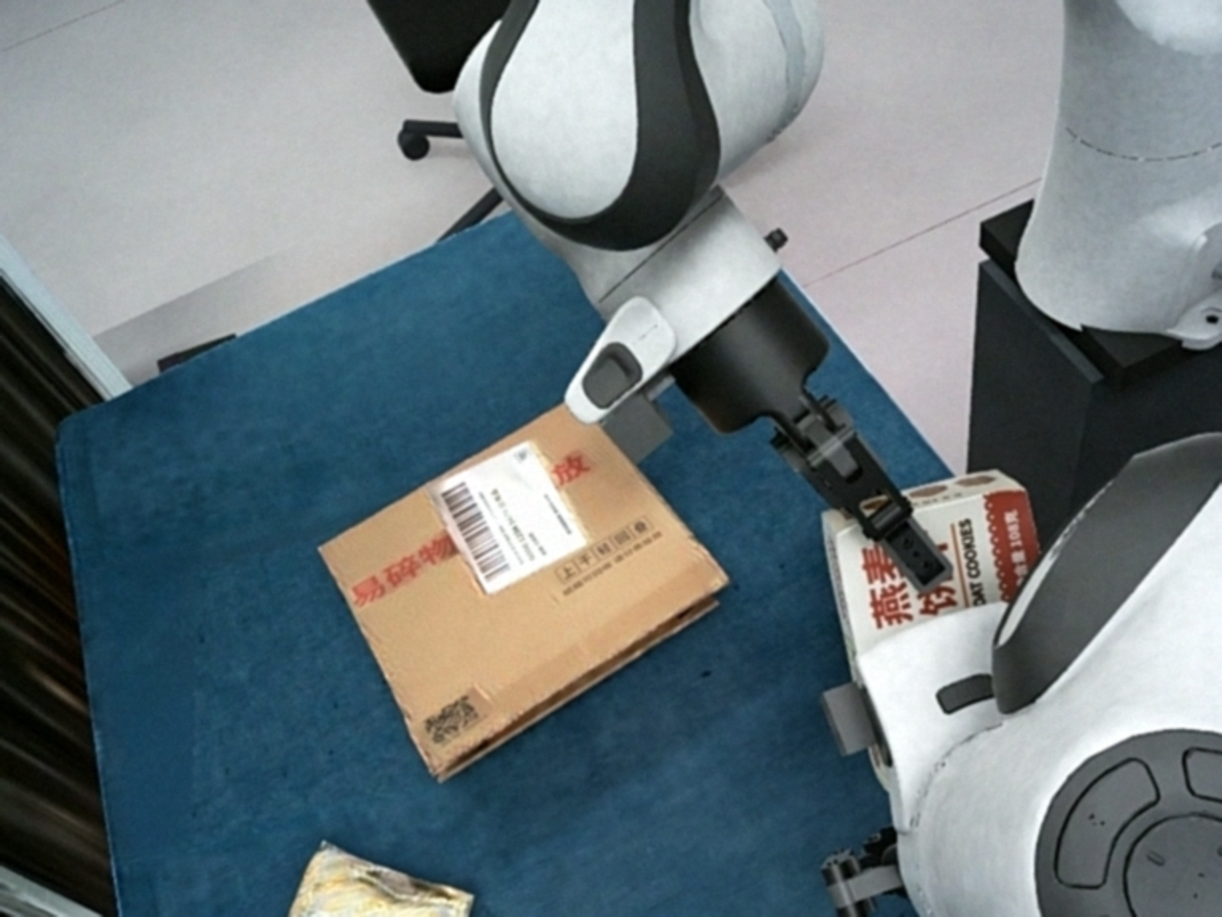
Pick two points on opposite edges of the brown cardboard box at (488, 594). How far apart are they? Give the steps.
Actual size ≈ 19.9 cm
Edges: (380, 664), (655, 489)
Apparent size = √((655 − 380)² + (664 − 489)²) = 326 px
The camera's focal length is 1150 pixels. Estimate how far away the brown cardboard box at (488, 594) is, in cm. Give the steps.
Distance = focal length × actual size / apparent size = 1150 × 19.9 / 326 = 70.2 cm
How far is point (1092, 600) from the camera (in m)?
0.32
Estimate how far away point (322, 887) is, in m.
0.66
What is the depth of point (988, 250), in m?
0.88
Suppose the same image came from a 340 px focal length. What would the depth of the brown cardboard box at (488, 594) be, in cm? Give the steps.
Distance = focal length × actual size / apparent size = 340 × 19.9 / 326 = 20.8 cm
